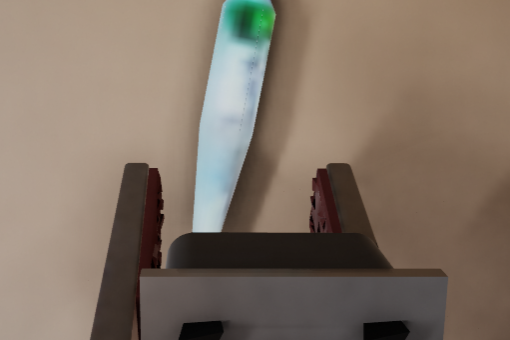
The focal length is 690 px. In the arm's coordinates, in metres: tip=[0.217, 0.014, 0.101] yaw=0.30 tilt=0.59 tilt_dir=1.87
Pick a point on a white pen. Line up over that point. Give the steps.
White pen: pixel (217, 124)
Going straight down, the gripper lands at: (228, 182)
Offset right in the picture ≈ -0.003 m
Offset up in the picture ≈ 0.017 m
Picture right, in the arm's axes = (cos(yaw), sin(yaw)) = (cos(0.30), sin(0.30)) = (0.955, 0.296)
Picture up, in the arm's axes = (-sin(yaw), cos(yaw)) = (-0.296, 0.955)
Move = offset right × picture right + offset up × picture up = -0.003 × (0.955, 0.296) + 0.017 × (-0.296, 0.955) = (-0.008, 0.015) m
Target = tip + move = (0.217, 0.014) + (-0.008, 0.015) = (0.209, 0.029) m
Length of the move = √((-0.008)² + 0.015²) = 0.017 m
Lined up to begin with (within 0.02 m)? 0.017 < 0.02, so yes
